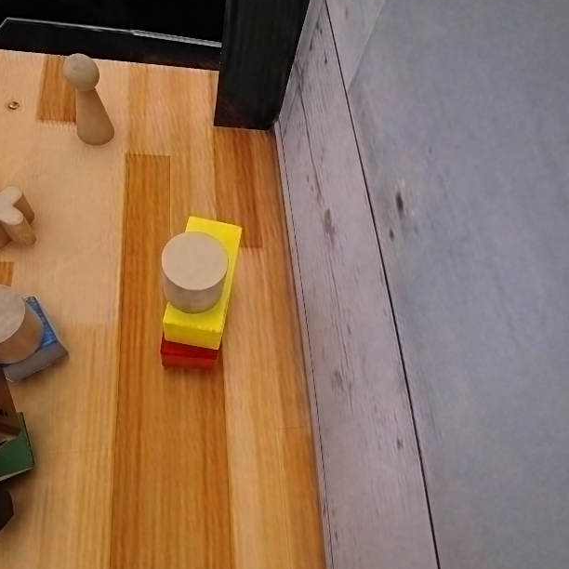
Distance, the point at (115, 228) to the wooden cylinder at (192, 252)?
about 118 mm
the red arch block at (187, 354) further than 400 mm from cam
no
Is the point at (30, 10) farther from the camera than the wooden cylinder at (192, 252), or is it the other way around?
the point at (30, 10)
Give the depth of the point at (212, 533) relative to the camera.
about 225 mm
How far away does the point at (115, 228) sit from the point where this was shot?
about 282 mm
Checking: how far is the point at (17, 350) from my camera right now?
about 199 mm
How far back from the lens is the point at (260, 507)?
about 235 mm
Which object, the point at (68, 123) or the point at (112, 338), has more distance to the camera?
the point at (68, 123)
